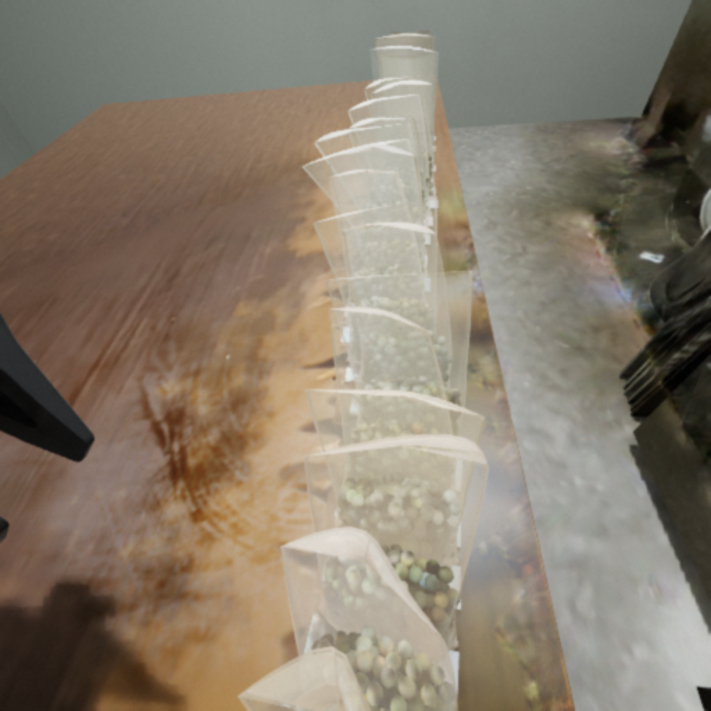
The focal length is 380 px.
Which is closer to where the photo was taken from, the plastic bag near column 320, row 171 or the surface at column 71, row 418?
surface at column 71, row 418
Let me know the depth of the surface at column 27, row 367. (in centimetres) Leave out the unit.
10
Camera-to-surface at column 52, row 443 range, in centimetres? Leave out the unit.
11
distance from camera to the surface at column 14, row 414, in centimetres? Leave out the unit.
11
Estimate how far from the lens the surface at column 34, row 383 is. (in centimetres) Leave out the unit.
10
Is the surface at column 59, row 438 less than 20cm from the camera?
yep
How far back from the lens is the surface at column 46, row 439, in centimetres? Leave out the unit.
11
